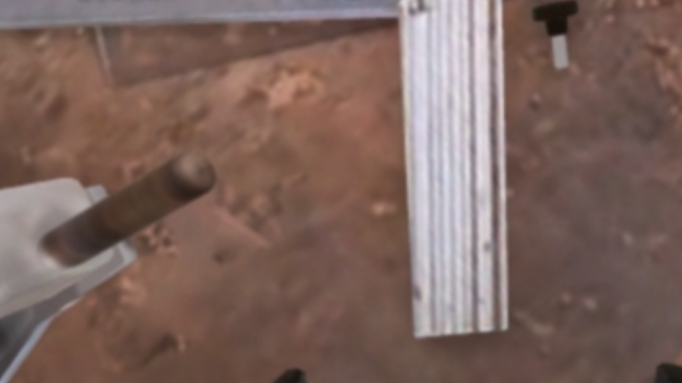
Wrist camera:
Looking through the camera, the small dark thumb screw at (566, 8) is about 12.7 cm away.
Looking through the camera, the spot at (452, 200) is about 14.7 cm away.
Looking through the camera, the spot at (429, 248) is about 15.1 cm away.
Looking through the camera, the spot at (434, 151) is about 14.7 cm away.
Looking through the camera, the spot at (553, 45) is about 13.9 cm away.
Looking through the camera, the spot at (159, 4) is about 17.7 cm away.
